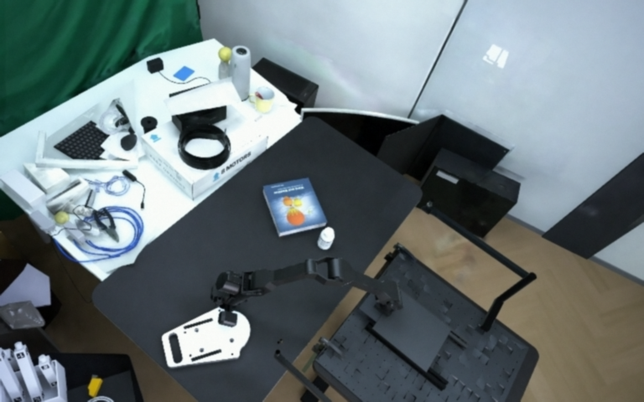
### Tell me the distance between the camera and point (96, 100). No need to be exact.
Approx. 203 cm

### Tell me the distance between the camera and the white cardboard box at (163, 147). No need to be exact.
Approx. 181 cm

### Tell me the distance between the camera and the yellow mug at (262, 91). No need to be exact.
Approx. 218 cm

### Tell me the distance between the camera and the black keyboard at (82, 141). No need to be exact.
Approx. 182 cm

### Tell me the distance between the camera and the white sheet at (210, 100). No need to be exact.
Approx. 182 cm

### Tell me the distance between the camera and the coiled black strap at (187, 136). No need to be exact.
Approx. 177 cm

### I need to know which of point (484, 280) and the blue book at (288, 212) is farther from the camera.
Point (484, 280)

### depth check: point (309, 98) vs point (238, 249), which is farther
Point (309, 98)

